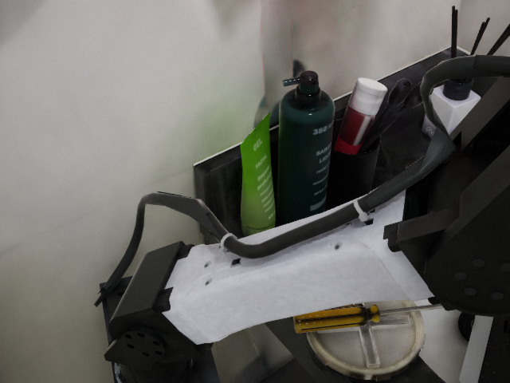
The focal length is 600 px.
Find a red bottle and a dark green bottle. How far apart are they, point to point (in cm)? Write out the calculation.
Red bottle: pixel (347, 136), depth ≈ 69.0 cm
Dark green bottle: pixel (307, 185), depth ≈ 65.8 cm
Offset in the image plane ≈ 7.4 cm
Depth offset = 69.0 − 65.8 = 3.2 cm
Total distance = √(offset in the image plane² + depth offset²) = √(7.4² + 3.2²) = 8.1 cm
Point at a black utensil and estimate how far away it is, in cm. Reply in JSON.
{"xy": [411, 101], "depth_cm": 63.2}
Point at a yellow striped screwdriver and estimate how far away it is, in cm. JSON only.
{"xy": [314, 324], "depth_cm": 58.3}
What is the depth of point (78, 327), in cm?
69.7
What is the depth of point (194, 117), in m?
0.618
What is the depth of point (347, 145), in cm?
69.4
